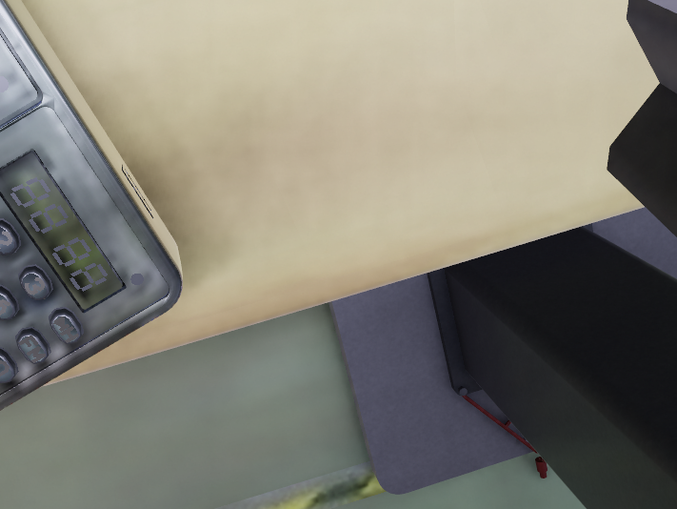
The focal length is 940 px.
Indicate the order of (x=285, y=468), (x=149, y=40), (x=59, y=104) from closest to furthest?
(x=59, y=104), (x=149, y=40), (x=285, y=468)

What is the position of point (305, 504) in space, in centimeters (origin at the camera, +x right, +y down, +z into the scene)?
(-4.2, 31.1, 116.4)

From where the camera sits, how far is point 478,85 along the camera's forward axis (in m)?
0.231

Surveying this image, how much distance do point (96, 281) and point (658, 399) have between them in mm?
589

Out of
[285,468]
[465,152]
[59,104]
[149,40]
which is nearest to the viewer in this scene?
[59,104]

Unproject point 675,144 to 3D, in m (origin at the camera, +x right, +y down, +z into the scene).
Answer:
(0.033, -0.011, 0.095)

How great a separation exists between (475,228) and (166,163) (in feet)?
0.263

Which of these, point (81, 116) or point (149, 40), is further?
point (149, 40)

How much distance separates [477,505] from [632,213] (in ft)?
1.379

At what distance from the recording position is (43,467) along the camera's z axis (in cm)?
107.0

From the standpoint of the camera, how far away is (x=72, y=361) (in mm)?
196

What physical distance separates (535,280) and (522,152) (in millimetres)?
715

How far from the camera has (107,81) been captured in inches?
8.27

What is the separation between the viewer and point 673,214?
3.56 inches

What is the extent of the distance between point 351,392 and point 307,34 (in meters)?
0.941

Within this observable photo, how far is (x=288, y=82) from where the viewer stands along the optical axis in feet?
0.721

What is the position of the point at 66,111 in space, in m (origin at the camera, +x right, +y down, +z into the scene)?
(-0.054, -0.028, 0.181)

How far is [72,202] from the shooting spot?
187 millimetres

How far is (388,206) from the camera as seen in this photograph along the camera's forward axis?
0.235 meters

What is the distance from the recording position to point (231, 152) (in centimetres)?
22.2

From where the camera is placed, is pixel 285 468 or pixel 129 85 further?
pixel 285 468

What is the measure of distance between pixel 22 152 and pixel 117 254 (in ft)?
0.093
